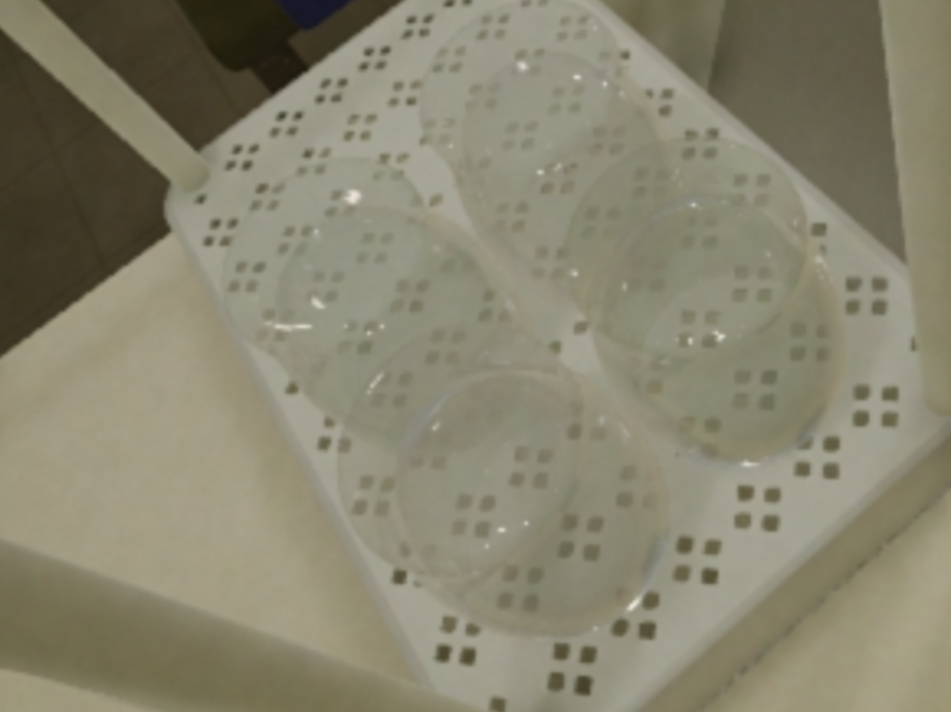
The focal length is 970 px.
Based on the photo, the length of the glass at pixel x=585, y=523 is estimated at 9cm.
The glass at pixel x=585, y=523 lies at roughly 23cm from the camera.
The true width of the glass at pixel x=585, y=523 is 6cm.
